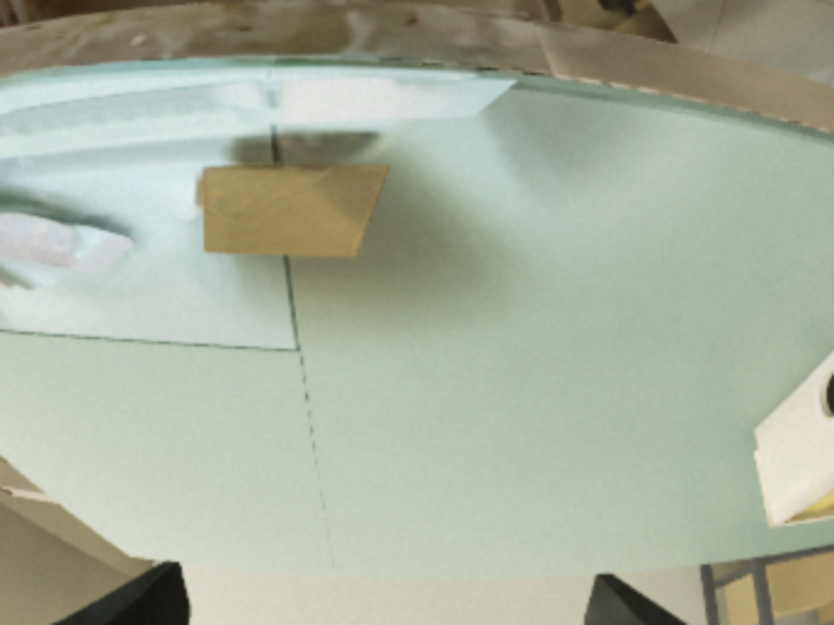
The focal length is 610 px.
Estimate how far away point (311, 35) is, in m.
0.17
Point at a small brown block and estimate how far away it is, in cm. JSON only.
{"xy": [321, 219], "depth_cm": 20.7}
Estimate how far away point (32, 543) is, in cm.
131.0
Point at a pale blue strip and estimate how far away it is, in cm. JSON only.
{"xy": [226, 107], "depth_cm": 16.8}
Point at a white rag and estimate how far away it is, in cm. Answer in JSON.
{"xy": [86, 243], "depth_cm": 20.4}
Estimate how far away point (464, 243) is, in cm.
21.8
